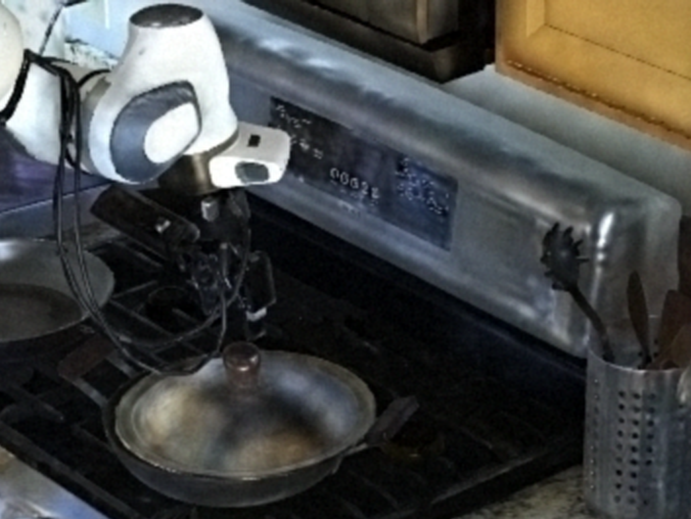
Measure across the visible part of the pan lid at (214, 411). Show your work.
Physical size ≈ 26.8 cm
Edge pixels: (115, 411), (375, 411)
Apparent size = 375 - 115 = 260 px
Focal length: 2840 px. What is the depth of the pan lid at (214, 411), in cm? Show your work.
Depth = focal length * physical size / apparent size = 2840 * 26.8 / 260 = 292.7 cm
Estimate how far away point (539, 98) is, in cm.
313.4
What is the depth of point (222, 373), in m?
2.915
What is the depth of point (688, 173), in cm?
298.0
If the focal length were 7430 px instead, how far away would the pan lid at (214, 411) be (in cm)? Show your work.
Depth = focal length * physical size / apparent size = 7430 * 26.8 / 260 = 765.9 cm
